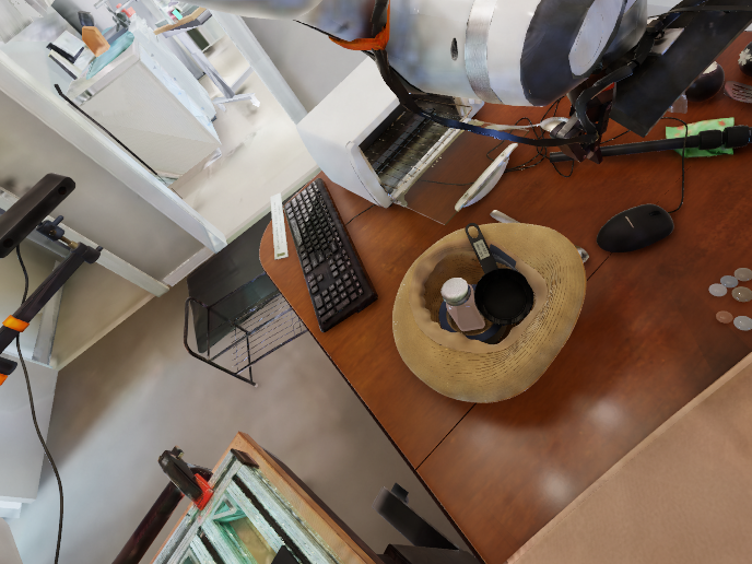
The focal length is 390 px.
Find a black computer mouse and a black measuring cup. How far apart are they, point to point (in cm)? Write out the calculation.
Black computer mouse: at (627, 235), depth: about 60.5 cm
Black measuring cup: at (516, 301), depth: about 60.8 cm
Offset across the image: about 19.9 cm
Depth offset = 60.8 - 60.5 = 0.3 cm
Distance = sqrt(offset across the image^2 + depth offset^2) = sqrt(19.9^2 + 0.3^2) = 19.9 cm
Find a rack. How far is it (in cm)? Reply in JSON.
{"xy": [257, 291], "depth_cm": 171.8}
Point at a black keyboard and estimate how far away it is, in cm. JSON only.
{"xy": [338, 286], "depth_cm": 82.1}
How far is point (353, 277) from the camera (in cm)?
80.7
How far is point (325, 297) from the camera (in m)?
0.820
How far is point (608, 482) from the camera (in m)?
0.471
